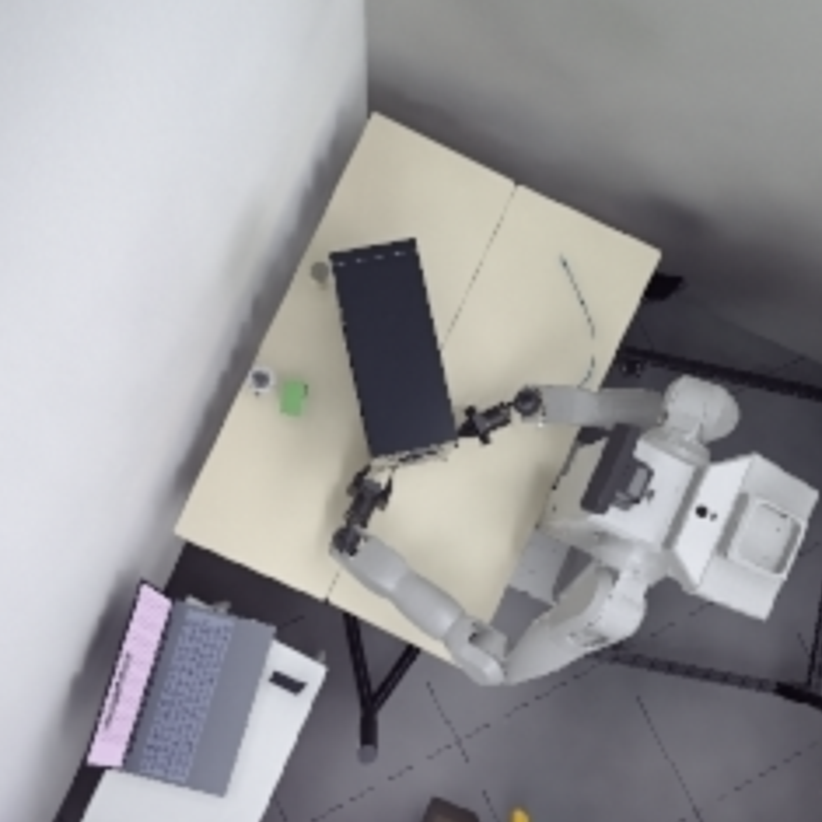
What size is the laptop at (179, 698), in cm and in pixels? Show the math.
Real span: about 45.2 cm
Edges: (154, 779), (207, 609)
Span in the image = sqrt((207 - 154)^2 + (779 - 609)^2) = 178 px
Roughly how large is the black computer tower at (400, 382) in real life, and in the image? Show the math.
Real span: about 49.1 cm
Edges: (370, 244), (418, 464)
Span in the image = sqrt((418 - 370)^2 + (464 - 244)^2) = 225 px
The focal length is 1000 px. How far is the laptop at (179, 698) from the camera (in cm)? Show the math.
Depth = focal length * real span / span in the image = 1000 * 45.2 / 178 = 253.9 cm
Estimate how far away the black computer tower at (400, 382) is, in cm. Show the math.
Depth = focal length * real span / span in the image = 1000 * 49.1 / 225 = 218.2 cm
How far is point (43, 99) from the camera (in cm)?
111.7
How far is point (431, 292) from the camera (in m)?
2.521
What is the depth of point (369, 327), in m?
2.077
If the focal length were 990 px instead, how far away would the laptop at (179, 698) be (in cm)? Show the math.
Depth = focal length * real span / span in the image = 990 * 45.2 / 178 = 251.4 cm
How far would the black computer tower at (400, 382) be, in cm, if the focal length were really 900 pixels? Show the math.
Depth = focal length * real span / span in the image = 900 * 49.1 / 225 = 196.4 cm
